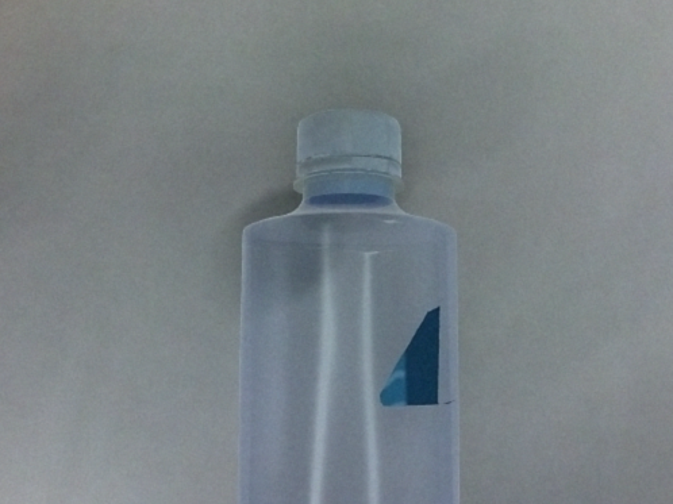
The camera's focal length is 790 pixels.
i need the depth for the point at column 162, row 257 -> The depth is 26.2 cm.
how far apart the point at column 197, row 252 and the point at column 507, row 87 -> Approximately 11.8 cm.
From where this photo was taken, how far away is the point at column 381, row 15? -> That's 27.2 cm.
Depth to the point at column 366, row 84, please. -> Depth: 26.9 cm.
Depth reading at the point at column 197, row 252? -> 26.2 cm or so.
